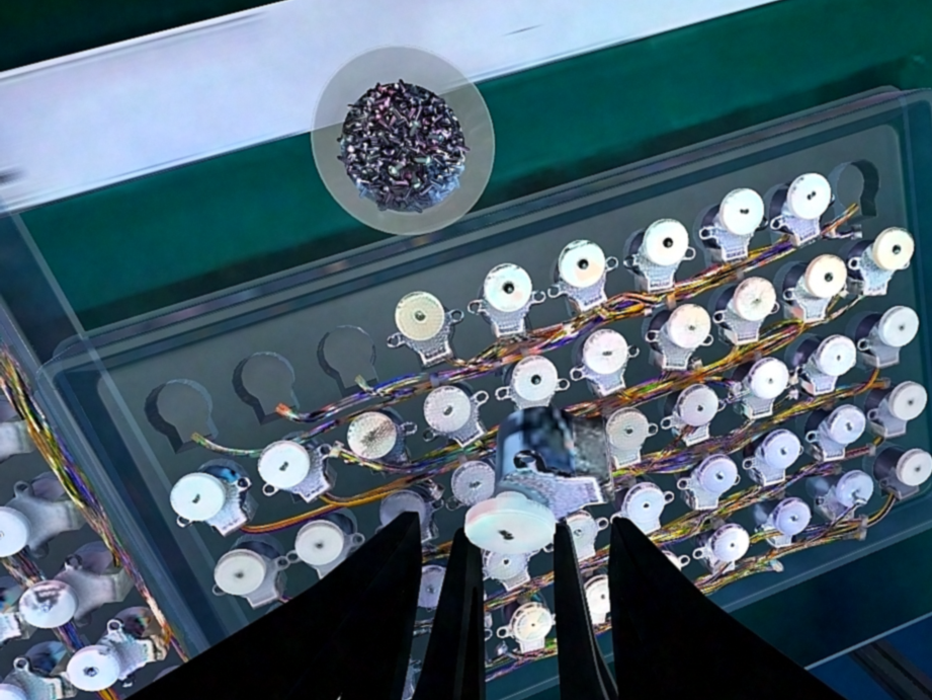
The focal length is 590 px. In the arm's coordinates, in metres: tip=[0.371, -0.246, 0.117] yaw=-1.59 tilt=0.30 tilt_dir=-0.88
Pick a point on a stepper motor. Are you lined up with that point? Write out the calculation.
Stepper motor: at (500, 295)
Going straight down, the gripper lands at: (442, 345)
Gap right in the picture ~ 0.026 m
Gap up in the picture ~ 0.024 m
Picture right, in the arm's axes = (cos(yaw), sin(yaw)) = (cos(-1.59), sin(-1.59)) = (-0.019, -1.000)
Picture up, in the arm's axes = (-sin(yaw), cos(yaw)) = (1.000, -0.019)
Move = gap right * picture right + gap up * picture up = 0.026 * (-0.019, -1.000) + 0.024 * (1.000, -0.019) = (0.024, -0.026) m
New position = tip + move = (0.371, -0.246) + (0.024, -0.026) = (0.395, -0.272) m
Distance to move = sqrt(0.024**2 + (-0.026)**2) = 0.035 m
Lined up (within 0.02 m)? 0.035 >= 0.02, so no
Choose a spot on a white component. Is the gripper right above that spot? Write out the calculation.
White component: at (691, 320)
Going straight down, the gripper lands at: (442, 345)
Gap right in the picture ~ 0.122 m
Gap up in the picture ~ 0.011 m
Picture right, in the arm's axes = (cos(yaw), sin(yaw)) = (cos(-1.59), sin(-1.59)) = (-0.019, -1.000)
Picture up, in the arm's axes = (-sin(yaw), cos(yaw)) = (1.000, -0.019)
Move = gap right * picture right + gap up * picture up = 0.122 * (-0.019, -1.000) + 0.011 * (1.000, -0.019) = (0.009, -0.122) m
New position = tip + move = (0.371, -0.246) + (0.009, -0.122) = (0.380, -0.368) m
Distance to move = sqrt(0.009**2 + (-0.122)**2) = 0.122 m
Lined up (within 0.02 m)? 0.122 >= 0.02, so no
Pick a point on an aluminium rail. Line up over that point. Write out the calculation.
Aluminium rail: at (150, 119)
Going straight down, the gripper lands at: (442, 345)
Gap right in the picture ~ -0.122 m
Gap up in the picture ~ 0.098 m
Picture right, in the arm's axes = (cos(yaw), sin(yaw)) = (cos(-1.59), sin(-1.59)) = (-0.019, -1.000)
Picture up, in the arm's axes = (-sin(yaw), cos(yaw)) = (1.000, -0.019)
Move = gap right * picture right + gap up * picture up = -0.122 * (-0.019, -1.000) + 0.098 * (1.000, -0.019) = (0.100, 0.120) m
New position = tip + move = (0.371, -0.246) + (0.100, 0.120) = (0.471, -0.126) m
Distance to move = sqrt(0.100**2 + 0.120**2) = 0.156 m
Lined up before moving (within 0.02 m)? 0.156 >= 0.02, so no
